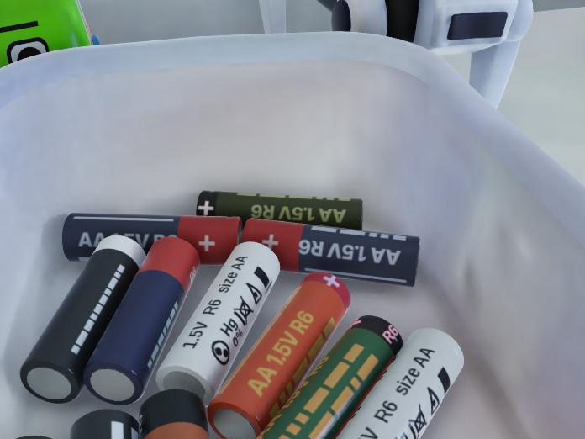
Prompt: Estimate how far from the lens the white battery at x=235, y=286 is. (Unit: cm) Answer in a sentence.
Response: From the viewpoint of this photo, the white battery at x=235, y=286 is 18 cm away.

